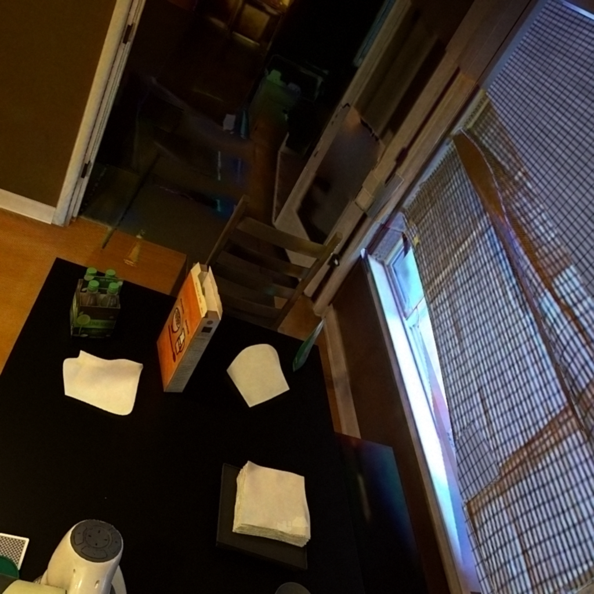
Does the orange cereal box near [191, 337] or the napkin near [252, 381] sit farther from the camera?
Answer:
The napkin.
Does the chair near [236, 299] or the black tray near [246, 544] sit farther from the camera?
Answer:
The chair.
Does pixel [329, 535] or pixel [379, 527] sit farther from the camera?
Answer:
Pixel [379, 527].
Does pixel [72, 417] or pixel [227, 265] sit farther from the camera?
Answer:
Pixel [227, 265].
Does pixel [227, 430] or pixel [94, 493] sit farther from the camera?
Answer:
Pixel [227, 430].
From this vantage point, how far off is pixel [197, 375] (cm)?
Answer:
~175 centimetres.
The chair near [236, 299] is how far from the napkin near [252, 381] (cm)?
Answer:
~67 centimetres.
